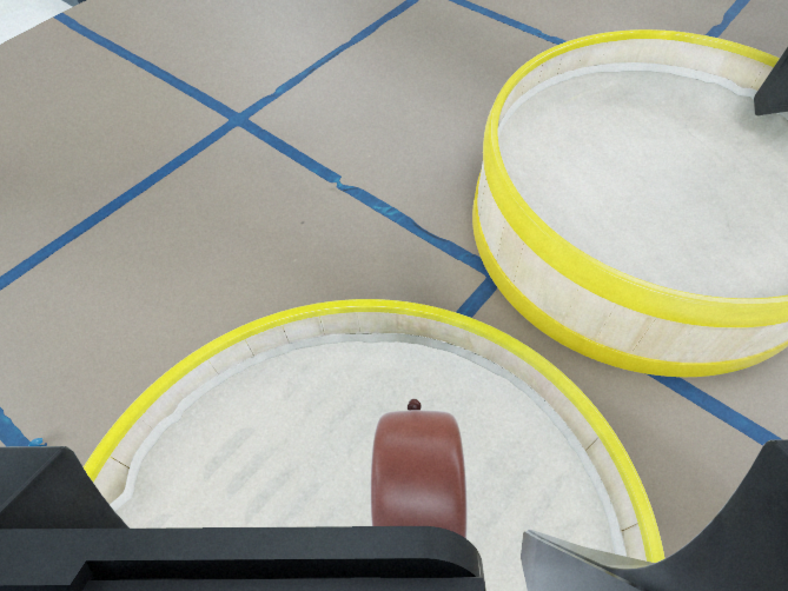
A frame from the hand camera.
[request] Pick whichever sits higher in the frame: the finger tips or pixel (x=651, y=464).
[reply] In the frame, pixel (x=651, y=464) appears higher than the finger tips.
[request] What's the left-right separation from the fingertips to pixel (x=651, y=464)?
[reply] 0.117 m right, more or less.
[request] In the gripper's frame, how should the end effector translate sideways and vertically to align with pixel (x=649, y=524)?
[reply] You'd move 0.081 m right and 0.018 m down.
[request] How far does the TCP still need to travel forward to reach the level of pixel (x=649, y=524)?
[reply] About 0.024 m along the axis.
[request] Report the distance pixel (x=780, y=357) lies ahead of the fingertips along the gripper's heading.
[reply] Close to 0.145 m.
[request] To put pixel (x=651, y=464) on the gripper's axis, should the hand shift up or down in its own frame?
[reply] In the gripper's own frame, pointing straight at pixel (x=651, y=464) requires the gripper to move down.
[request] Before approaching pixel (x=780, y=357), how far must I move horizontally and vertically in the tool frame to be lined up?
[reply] Move the gripper 0.203 m right and 0.019 m down.
